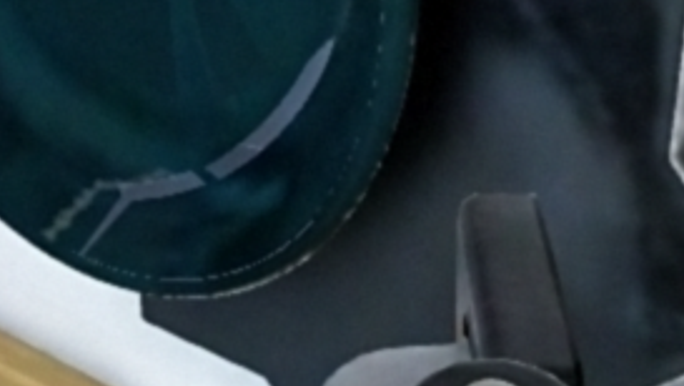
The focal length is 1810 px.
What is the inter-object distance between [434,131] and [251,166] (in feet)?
0.101

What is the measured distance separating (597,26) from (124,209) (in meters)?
0.092

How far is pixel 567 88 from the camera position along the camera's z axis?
0.267 meters

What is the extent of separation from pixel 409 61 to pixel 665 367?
0.067 meters

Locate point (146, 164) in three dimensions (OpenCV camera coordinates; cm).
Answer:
(-3.3, -0.5, 30.9)

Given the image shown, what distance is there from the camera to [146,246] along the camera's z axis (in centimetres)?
30.0

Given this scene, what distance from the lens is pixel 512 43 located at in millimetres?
269

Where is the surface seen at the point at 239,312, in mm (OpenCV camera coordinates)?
(-19, 22, 330)

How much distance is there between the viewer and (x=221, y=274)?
0.285 meters

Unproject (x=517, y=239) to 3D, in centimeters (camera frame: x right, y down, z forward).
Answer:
(1.5, 0.4, 15.3)

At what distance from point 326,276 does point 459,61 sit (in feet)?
0.179

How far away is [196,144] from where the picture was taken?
0.303m

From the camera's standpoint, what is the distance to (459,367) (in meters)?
0.126

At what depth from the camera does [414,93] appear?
0.934 feet

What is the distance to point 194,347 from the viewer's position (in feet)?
1.170

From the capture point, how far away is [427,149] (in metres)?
0.288
